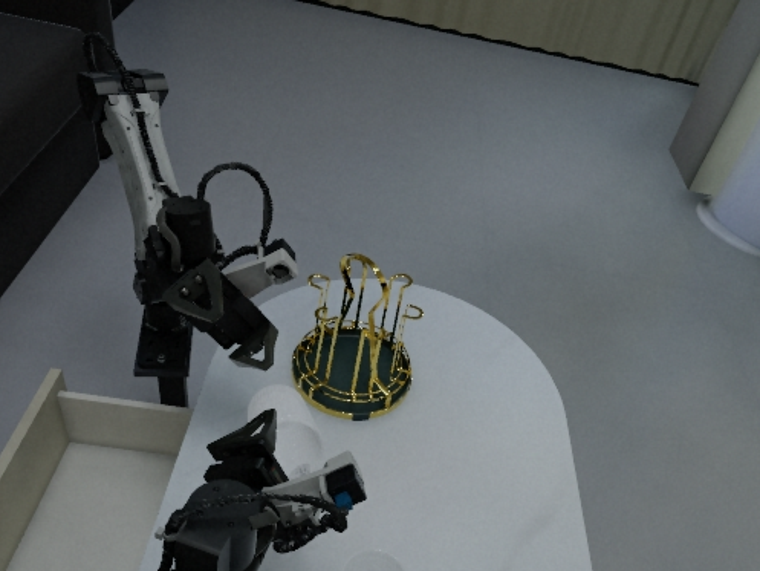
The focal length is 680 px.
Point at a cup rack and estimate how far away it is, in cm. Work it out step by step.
Position in the image: (350, 377)
Edges: (342, 417), (373, 262)
Apparent size = √((373 − 342)² + (417 − 262)²) = 158 px
True size ≈ 25.1 cm
Distance = focal length × true size ÷ apparent size = 680 × 25.1 ÷ 158 = 108.0 cm
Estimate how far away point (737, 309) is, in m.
2.19
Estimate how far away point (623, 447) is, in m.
1.67
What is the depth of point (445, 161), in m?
2.52
